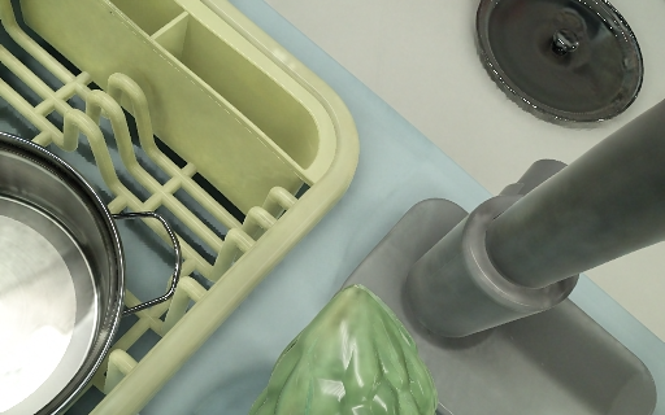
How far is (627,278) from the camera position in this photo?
355 mm

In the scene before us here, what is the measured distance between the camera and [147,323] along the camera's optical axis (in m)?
0.247

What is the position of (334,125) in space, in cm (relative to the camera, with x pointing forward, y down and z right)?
(22.4, -2.5, 0.1)

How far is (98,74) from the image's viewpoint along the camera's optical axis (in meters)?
0.255

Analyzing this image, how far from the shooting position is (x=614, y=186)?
0.108 metres

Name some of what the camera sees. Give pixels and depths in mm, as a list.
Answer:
- pot lid (551,38): 402 mm
- yellow dish rack (209,109): 225 mm

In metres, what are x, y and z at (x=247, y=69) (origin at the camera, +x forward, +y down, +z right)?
(0.230, -0.042, -0.026)

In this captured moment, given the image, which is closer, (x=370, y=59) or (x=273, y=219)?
(x=273, y=219)

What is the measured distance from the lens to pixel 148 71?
23.3 centimetres

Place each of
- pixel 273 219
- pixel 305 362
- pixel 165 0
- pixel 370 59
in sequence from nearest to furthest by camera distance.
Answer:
pixel 305 362 → pixel 273 219 → pixel 165 0 → pixel 370 59

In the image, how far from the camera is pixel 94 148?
0.228 m

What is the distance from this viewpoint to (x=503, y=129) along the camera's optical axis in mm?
373

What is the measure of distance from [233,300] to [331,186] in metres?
0.044

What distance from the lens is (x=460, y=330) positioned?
18.2cm

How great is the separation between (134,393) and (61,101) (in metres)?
0.117

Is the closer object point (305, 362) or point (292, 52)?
point (305, 362)

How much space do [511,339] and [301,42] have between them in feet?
0.378

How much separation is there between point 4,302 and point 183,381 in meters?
0.083
